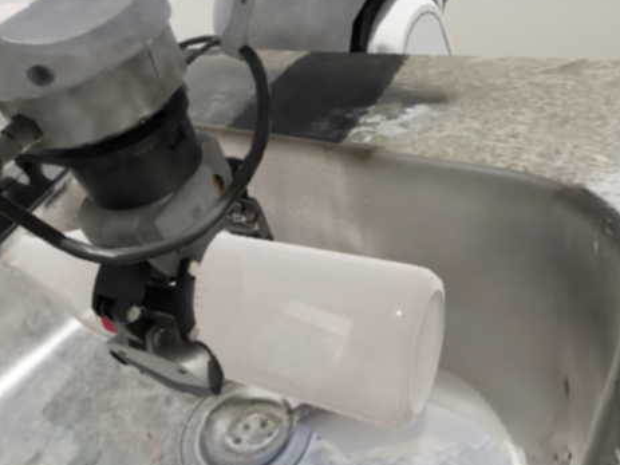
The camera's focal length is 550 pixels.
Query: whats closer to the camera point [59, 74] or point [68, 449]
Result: Point [59, 74]
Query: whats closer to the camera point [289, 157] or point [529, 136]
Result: Point [529, 136]
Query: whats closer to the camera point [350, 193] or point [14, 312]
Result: Point [350, 193]
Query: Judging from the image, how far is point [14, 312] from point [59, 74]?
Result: Around 319 millimeters
